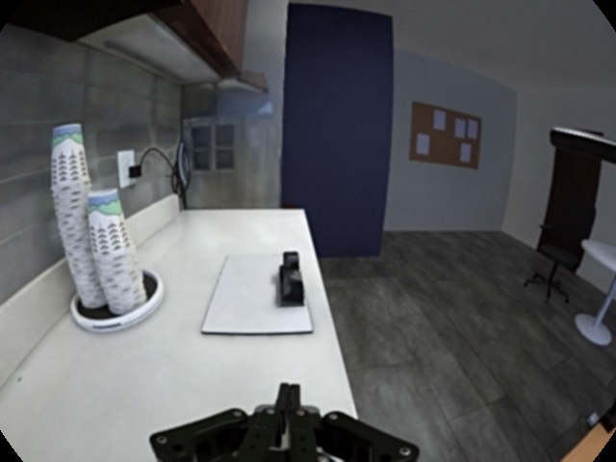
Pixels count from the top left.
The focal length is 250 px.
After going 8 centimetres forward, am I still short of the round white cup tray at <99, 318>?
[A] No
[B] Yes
[B]
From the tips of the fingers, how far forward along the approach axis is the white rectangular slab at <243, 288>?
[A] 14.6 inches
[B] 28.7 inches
[A]
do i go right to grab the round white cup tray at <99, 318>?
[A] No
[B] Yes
[A]
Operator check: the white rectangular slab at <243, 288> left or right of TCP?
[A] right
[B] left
[B]
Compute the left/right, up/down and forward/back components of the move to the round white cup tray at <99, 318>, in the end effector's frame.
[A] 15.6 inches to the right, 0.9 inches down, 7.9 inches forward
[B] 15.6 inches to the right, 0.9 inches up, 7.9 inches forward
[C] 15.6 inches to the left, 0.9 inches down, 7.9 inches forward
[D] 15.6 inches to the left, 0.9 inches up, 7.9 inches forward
[C]
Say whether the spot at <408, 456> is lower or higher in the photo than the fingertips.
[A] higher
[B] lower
[B]
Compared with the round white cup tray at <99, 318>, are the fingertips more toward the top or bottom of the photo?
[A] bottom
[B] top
[A]
